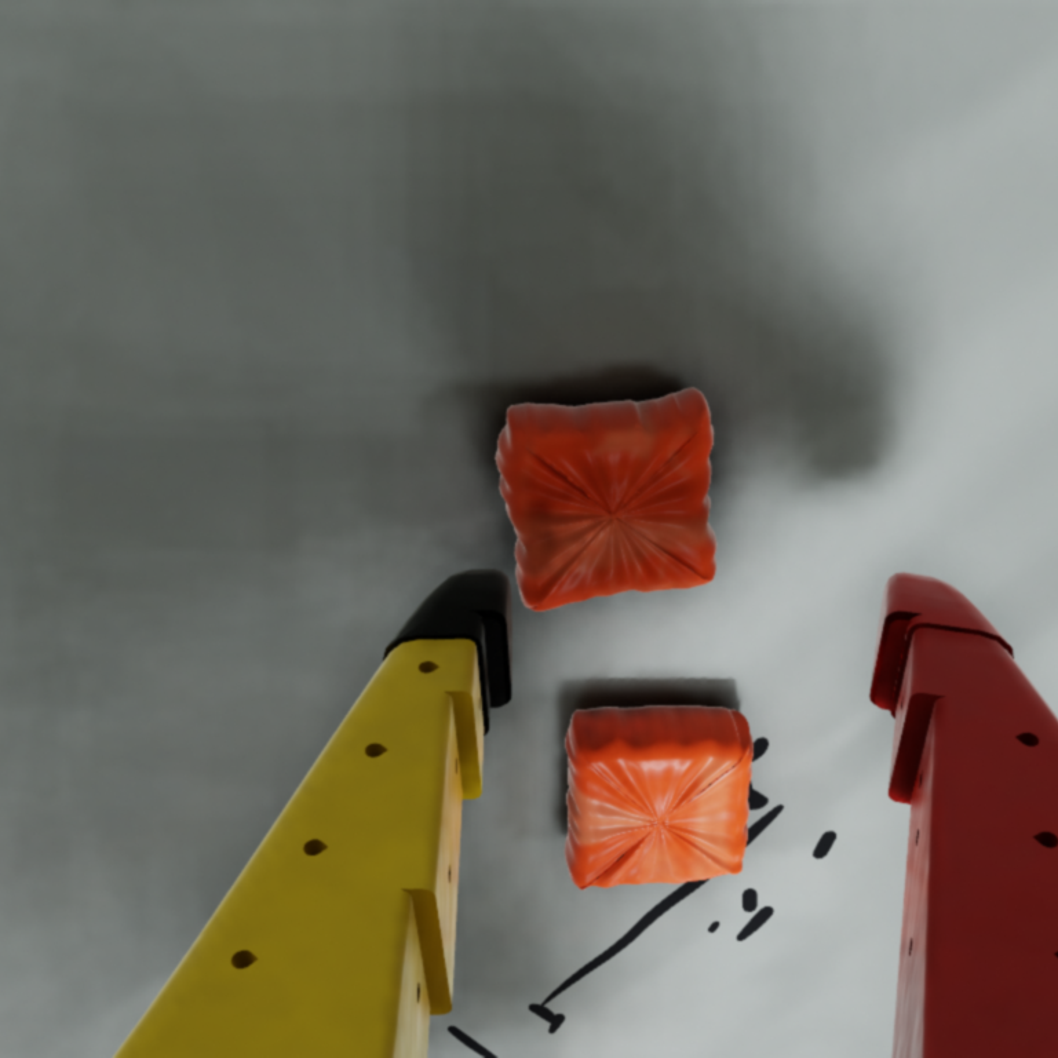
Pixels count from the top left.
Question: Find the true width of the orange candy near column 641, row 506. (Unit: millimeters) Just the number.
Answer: 20

